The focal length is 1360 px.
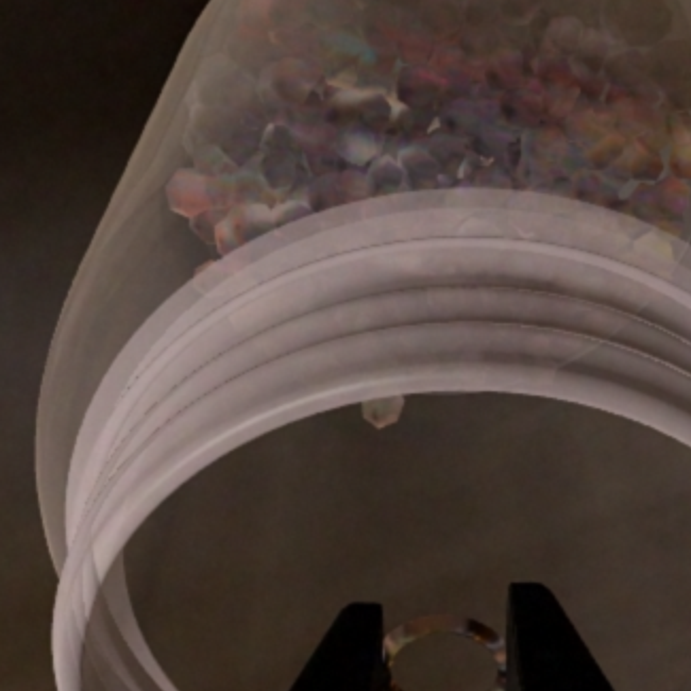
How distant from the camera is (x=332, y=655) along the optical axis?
10.0 centimetres

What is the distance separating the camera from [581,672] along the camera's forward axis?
0.090m

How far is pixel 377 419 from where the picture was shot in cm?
20.2

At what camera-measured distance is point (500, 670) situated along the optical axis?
0.111 meters

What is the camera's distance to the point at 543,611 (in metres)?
0.100

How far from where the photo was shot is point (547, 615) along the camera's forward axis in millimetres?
100

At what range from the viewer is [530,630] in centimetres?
9.7

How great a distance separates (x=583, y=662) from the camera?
0.091 m

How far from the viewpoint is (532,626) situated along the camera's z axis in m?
0.098
